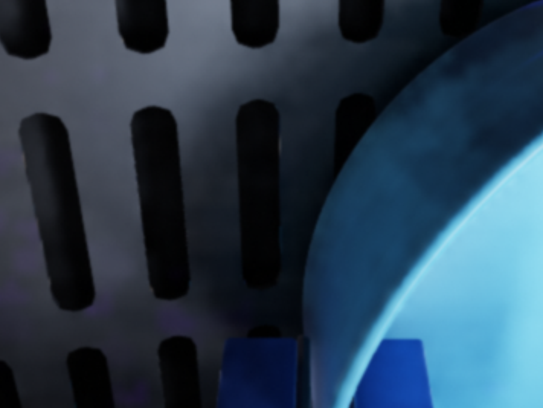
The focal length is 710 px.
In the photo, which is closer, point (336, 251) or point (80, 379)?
point (336, 251)

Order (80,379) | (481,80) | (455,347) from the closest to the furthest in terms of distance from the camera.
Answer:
(481,80) < (455,347) < (80,379)

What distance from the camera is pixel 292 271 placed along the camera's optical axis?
126mm

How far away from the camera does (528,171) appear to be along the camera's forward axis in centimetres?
11.5

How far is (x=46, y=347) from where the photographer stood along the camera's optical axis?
125 millimetres

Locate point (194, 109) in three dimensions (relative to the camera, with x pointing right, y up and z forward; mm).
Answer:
(-12, 14, 109)

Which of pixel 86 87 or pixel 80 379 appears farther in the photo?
pixel 80 379

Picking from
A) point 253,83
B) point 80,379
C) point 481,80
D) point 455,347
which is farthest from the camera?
point 80,379

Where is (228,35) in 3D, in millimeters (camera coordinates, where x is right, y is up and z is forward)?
(-6, 25, 104)

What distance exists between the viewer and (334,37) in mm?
107

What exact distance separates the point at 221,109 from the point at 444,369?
0.213 ft

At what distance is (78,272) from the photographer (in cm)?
14.0

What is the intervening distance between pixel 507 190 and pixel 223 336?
5.7cm

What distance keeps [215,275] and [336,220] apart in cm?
3.2

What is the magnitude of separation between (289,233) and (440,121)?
0.141ft

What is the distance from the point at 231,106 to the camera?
109 millimetres

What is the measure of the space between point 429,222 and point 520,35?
3.5cm

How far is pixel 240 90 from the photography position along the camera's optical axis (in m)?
0.108

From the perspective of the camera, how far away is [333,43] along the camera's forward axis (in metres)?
0.107

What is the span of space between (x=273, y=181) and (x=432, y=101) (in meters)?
0.050

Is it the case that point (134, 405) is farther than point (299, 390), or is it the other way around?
point (134, 405)

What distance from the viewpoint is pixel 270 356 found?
0.309 ft

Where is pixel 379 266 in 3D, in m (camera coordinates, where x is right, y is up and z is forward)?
(0.012, -0.007, 0.076)
